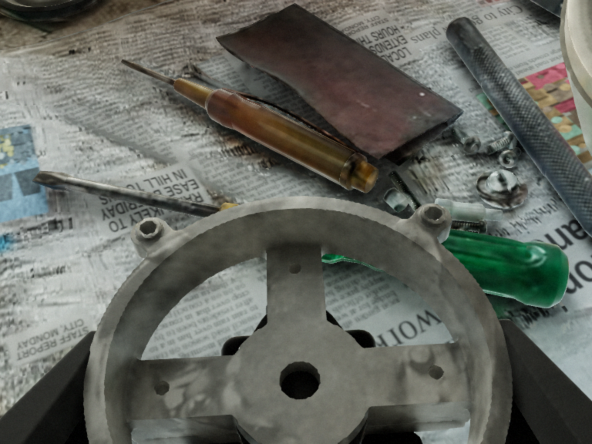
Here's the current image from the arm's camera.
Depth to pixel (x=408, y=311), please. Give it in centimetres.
19.7
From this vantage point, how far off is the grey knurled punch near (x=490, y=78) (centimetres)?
25.2
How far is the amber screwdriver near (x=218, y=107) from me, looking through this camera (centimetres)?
24.3
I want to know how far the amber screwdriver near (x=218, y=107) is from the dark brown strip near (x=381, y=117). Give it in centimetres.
6.3
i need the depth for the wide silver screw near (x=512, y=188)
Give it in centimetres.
22.1
